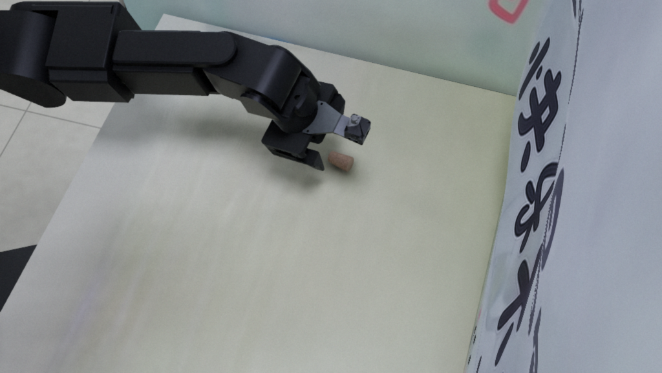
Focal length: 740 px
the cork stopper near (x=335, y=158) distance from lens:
105.3 cm
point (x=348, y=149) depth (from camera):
108.0 cm
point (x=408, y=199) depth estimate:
103.7 cm
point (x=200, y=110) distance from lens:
112.0 cm
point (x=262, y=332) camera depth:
94.9 cm
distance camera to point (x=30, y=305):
97.5 cm
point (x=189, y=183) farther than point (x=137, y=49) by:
19.5 cm
